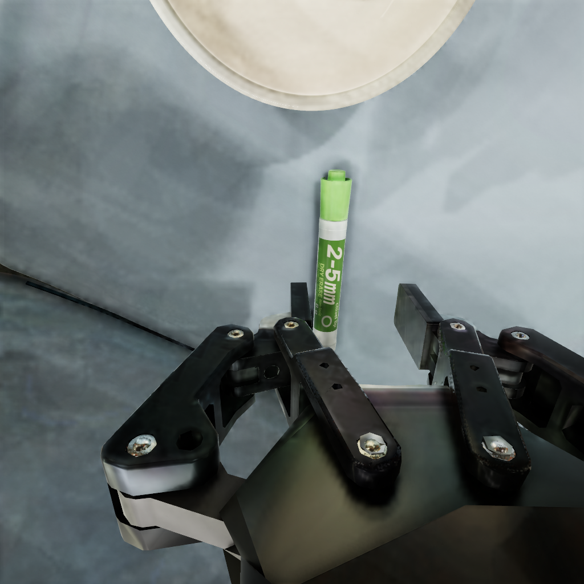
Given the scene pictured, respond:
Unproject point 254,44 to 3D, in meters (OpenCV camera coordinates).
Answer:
(-0.017, -0.114, 0.169)

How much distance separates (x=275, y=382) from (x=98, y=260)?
169 mm

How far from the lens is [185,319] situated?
258 mm

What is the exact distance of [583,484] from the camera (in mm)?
74

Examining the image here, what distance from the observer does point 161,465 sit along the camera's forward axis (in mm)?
74

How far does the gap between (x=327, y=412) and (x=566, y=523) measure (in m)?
0.05

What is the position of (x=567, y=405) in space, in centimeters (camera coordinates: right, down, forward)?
(7.9, 3.2, 10.5)

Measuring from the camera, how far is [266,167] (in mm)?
212

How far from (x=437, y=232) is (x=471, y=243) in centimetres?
2.3

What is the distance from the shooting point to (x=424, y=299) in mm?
152

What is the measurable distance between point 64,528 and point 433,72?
0.927 ft

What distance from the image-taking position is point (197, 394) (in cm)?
9.3

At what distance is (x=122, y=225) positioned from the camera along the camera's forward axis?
0.22 meters

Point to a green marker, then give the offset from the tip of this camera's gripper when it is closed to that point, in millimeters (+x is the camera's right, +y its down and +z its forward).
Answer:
(323,319), offset (-7, 14, 68)

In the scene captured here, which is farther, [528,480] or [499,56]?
[499,56]

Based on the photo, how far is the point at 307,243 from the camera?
0.762ft

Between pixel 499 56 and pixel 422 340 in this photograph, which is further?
pixel 499 56

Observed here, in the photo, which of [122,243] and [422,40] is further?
[122,243]
